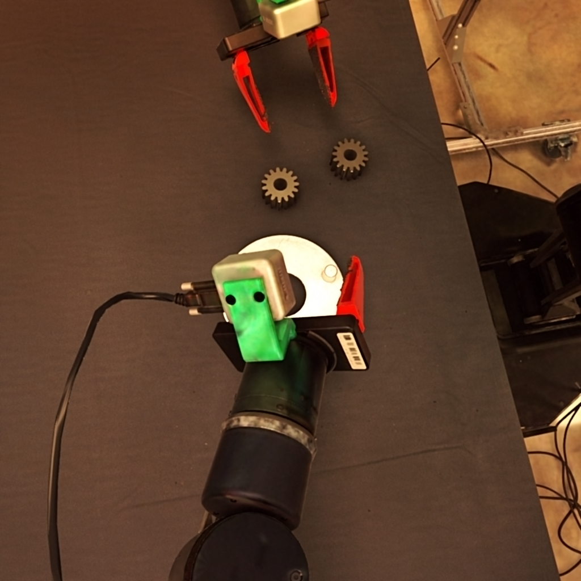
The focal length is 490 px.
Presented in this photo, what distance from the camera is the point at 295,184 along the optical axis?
1.799ft

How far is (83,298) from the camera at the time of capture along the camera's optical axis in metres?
0.53

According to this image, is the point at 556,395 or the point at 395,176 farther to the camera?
the point at 556,395

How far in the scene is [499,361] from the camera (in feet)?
1.77

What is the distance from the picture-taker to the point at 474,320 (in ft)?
1.80

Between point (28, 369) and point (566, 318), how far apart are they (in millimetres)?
1062

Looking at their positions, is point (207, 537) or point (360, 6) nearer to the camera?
point (207, 537)

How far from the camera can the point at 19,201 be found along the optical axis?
1.820ft

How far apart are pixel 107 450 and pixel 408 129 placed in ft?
1.65

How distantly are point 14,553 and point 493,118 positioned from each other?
1.73 m

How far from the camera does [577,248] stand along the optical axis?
2.491ft

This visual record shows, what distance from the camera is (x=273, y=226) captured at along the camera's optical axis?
1.849 ft

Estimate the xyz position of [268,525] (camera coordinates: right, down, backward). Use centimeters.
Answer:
(-1.2, 12.2, -25.3)

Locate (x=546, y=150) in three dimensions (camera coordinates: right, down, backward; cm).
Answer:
(84.9, -46.6, -161.8)

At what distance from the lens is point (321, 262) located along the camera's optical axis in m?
0.55

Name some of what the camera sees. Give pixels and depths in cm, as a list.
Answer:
- planetary gear (336, 163): 56.5 cm

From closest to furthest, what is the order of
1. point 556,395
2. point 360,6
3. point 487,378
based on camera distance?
1. point 487,378
2. point 360,6
3. point 556,395
